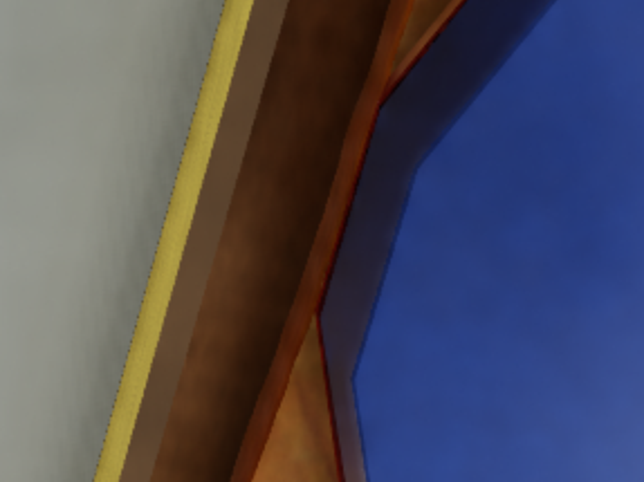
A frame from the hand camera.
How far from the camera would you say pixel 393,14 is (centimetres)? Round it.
17 cm

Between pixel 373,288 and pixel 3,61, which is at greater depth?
pixel 3,61

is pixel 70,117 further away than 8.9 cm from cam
yes

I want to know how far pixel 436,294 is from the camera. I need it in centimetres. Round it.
15 cm

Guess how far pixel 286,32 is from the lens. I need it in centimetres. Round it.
18 cm

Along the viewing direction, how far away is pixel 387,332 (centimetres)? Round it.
15 cm

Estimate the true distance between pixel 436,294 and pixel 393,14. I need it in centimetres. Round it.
4 cm

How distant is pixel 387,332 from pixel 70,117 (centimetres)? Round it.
5 cm

